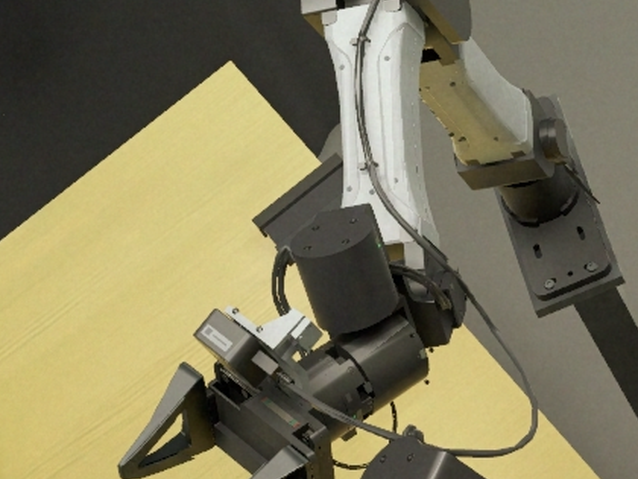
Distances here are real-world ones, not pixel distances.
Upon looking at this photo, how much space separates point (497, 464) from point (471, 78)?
13.72 inches

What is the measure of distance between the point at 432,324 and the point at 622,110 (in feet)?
5.023

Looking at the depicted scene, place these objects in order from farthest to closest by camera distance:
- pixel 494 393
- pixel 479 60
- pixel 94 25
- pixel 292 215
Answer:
1. pixel 94 25
2. pixel 292 215
3. pixel 494 393
4. pixel 479 60

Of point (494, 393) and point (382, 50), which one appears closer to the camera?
point (382, 50)

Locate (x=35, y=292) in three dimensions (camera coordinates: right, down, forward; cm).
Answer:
(-26.3, 4.9, 242.4)

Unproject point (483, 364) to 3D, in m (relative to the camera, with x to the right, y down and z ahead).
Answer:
(0.140, 0.106, 2.200)

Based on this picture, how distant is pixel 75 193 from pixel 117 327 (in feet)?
0.552

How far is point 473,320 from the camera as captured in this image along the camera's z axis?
314.7 centimetres

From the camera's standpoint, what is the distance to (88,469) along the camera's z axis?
7.529 feet

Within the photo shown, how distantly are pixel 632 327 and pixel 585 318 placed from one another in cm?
5.5

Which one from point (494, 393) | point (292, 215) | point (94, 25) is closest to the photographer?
point (494, 393)

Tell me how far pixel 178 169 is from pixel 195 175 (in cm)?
2.1

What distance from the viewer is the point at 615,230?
313.9 cm

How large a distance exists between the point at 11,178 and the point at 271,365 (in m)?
1.455

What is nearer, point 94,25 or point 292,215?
point 292,215

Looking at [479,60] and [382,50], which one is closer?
[382,50]

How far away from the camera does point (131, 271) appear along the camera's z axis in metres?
2.395

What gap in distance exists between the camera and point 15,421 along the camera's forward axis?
92.61 inches

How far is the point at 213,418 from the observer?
1710 mm

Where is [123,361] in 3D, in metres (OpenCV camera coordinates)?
(-0.176, 0.109, 2.344)

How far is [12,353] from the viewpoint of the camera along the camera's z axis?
2.395 m

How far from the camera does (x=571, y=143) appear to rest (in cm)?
227.2

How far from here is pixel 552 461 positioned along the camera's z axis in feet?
6.976
